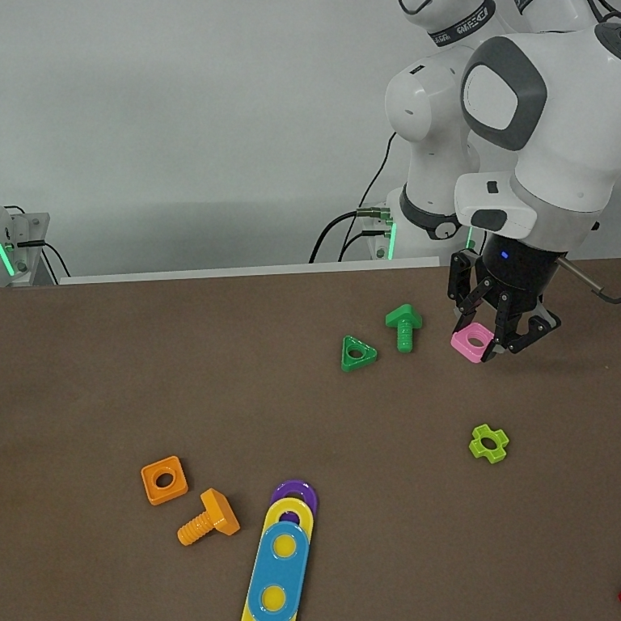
Would the green cross-shaped nut located at column 479, row 433 be more than 60 in from the camera in this shot? Answer: nope
Is the blue plate located at column 289, row 576 more distant from the camera than 40 in? Answer: nope
From the camera's point of view, which is nearer: the yellow plate located at column 270, row 519 or the spot at pixel column 48, row 364? Answer: yellow plate located at column 270, row 519
